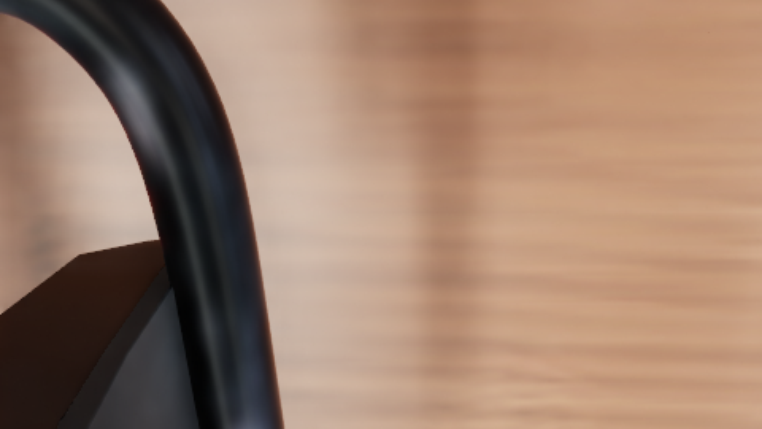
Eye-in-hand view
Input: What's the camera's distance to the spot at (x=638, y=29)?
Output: 11.1 centimeters.
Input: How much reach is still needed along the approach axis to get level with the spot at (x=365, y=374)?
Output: The spot at (x=365, y=374) is 3.2 centimeters ahead.
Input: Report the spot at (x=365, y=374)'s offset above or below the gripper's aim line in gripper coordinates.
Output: The gripper should go 3.4 centimeters down.
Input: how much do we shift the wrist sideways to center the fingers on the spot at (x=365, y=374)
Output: From here, 2.1 centimeters to the left.
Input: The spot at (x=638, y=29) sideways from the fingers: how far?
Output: Close to 1.4 centimeters to the right.
